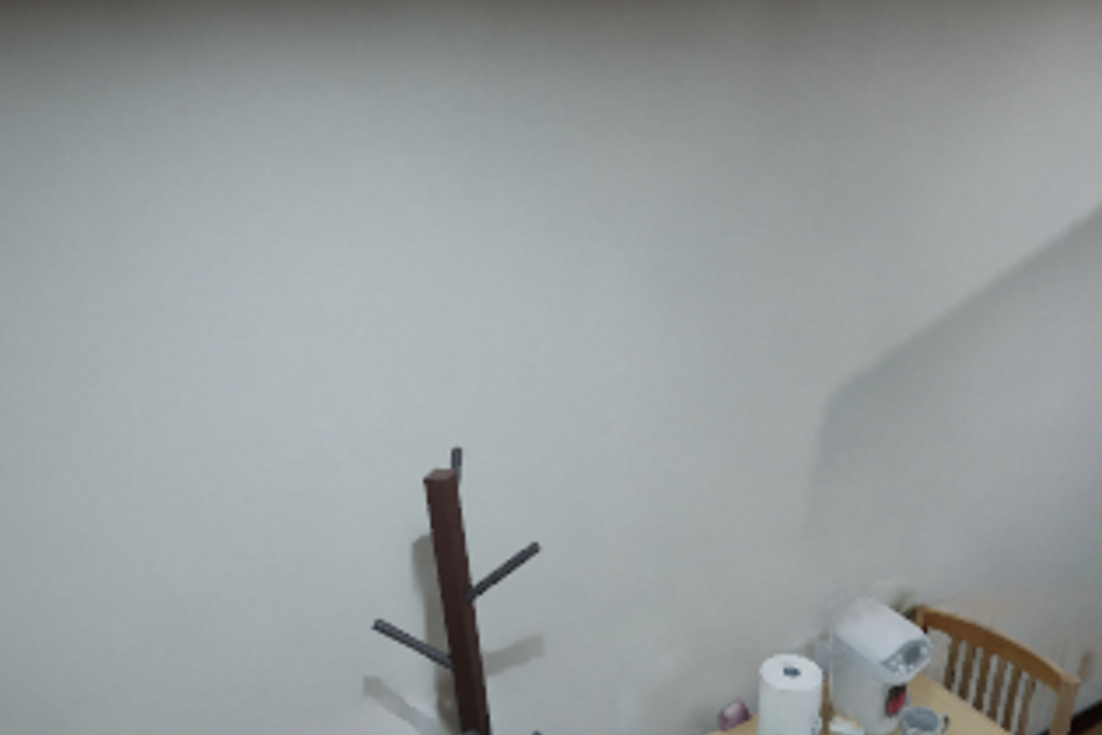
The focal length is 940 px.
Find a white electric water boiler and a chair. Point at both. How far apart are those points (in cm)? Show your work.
White electric water boiler: pixel (879, 673), depth ~ 225.4 cm
Chair: pixel (1065, 705), depth ~ 234.8 cm
Gap across the image ~ 50.3 cm
Depth gap = 234.8 - 225.4 = 9.4 cm
Straight-line distance = sqrt(gap across the image**2 + depth gap**2) = sqrt(50.3**2 + 9.4**2) = 51.2 cm
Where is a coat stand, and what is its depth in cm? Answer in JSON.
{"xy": [446, 537], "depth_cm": 154.9}
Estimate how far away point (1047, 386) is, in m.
2.692
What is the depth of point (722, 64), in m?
1.886
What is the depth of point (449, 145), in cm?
167.0
